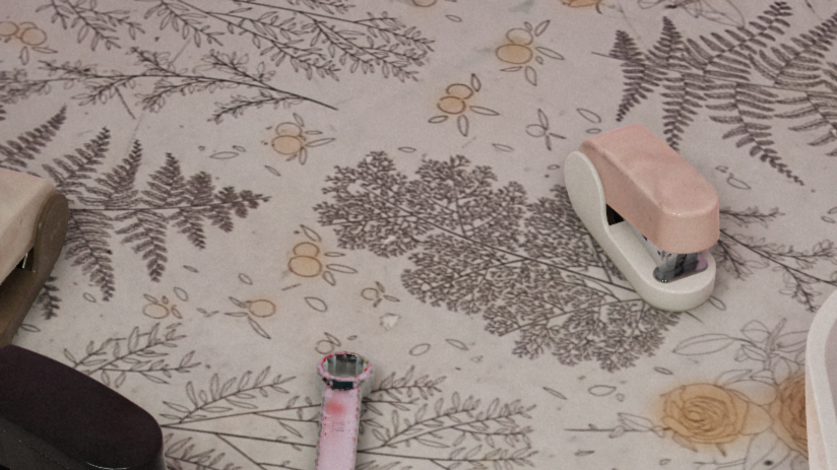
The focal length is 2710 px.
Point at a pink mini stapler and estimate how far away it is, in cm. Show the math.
Pixel: (643, 176)
Edge pixels: (592, 136), (712, 288)
Apparent size = sqrt((712 - 592)^2 + (288 - 136)^2) = 194 px
True size ≈ 6.5 cm
Distance = focal length * true size / apparent size = 2710 * 6.5 / 194 = 90.8 cm
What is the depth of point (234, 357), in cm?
86.5
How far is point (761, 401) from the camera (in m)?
0.87
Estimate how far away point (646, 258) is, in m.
0.89
